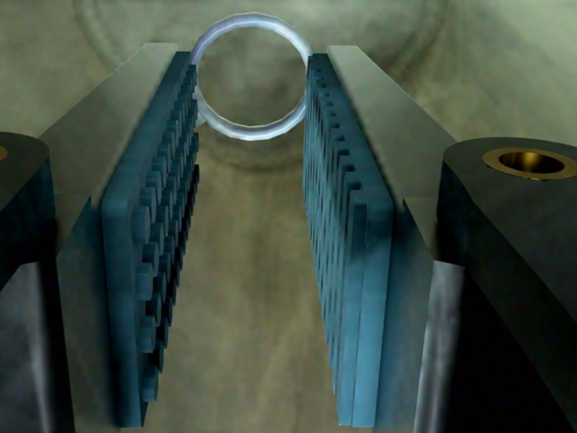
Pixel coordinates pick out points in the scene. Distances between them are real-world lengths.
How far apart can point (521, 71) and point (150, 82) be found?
0.331 feet

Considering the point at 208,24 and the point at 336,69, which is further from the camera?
the point at 208,24

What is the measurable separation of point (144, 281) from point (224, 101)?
0.606 ft

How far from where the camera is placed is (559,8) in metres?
0.139

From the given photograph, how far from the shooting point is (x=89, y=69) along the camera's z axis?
21.5cm

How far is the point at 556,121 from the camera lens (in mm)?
140

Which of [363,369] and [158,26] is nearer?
[363,369]

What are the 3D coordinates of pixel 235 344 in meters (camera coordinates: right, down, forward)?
(-0.011, 0.027, 0.155)

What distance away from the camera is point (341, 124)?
0.250ft

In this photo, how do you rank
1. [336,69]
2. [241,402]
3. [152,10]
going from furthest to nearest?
1. [152,10]
2. [241,402]
3. [336,69]

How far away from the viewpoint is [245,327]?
162mm

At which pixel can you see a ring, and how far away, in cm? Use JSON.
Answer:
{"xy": [221, 25], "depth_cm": 10.5}

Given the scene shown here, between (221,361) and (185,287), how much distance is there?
0.082ft

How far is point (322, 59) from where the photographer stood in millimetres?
106

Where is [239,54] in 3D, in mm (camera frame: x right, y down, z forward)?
(-16, -51, 233)

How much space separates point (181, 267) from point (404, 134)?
3.3 centimetres

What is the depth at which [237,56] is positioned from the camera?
23.4 cm

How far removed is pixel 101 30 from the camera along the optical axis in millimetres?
228
